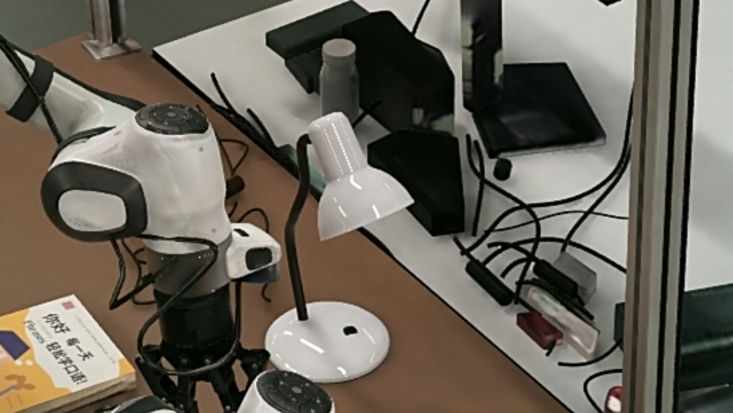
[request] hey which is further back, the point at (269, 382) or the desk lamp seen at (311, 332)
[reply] desk lamp seen at (311, 332)
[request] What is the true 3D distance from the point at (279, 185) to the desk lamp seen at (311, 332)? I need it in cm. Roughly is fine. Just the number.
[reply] 35
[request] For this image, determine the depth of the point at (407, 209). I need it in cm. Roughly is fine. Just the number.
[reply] 385
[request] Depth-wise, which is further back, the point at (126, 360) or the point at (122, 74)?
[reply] point at (122, 74)
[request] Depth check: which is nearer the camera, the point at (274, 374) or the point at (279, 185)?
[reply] point at (274, 374)
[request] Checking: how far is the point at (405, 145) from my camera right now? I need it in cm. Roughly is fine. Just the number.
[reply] 391
